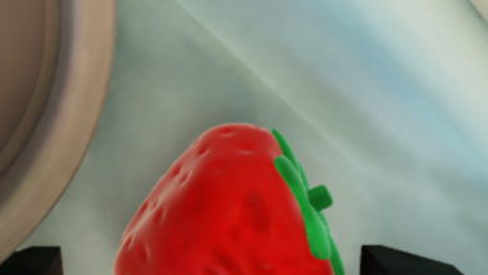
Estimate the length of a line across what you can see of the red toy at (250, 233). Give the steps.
True size: about 4.0 cm
Opposite edges: (136, 212), (339, 250)
Size in pixels = sqrt((339 - 136)^2 + (250 - 212)^2) = 207 px
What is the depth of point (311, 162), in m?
0.113
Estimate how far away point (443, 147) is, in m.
0.064
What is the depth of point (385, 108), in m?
0.066
